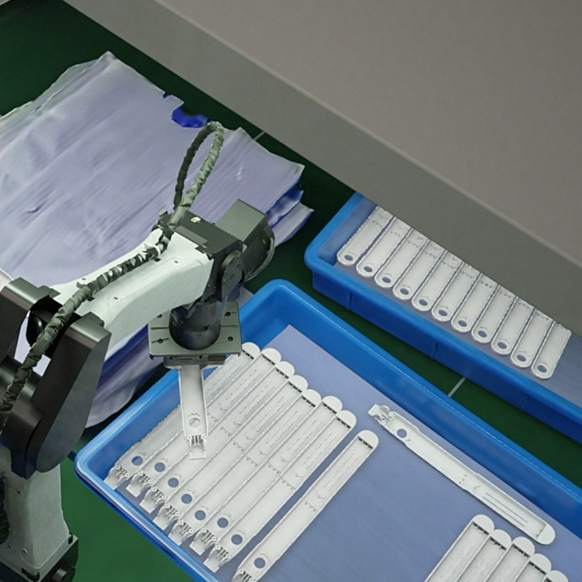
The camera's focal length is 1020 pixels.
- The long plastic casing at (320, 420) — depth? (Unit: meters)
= 1.29
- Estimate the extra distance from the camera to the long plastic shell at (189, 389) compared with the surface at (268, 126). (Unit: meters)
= 0.55
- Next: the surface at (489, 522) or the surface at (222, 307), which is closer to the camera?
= surface at (222, 307)
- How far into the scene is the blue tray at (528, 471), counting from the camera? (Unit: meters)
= 1.22
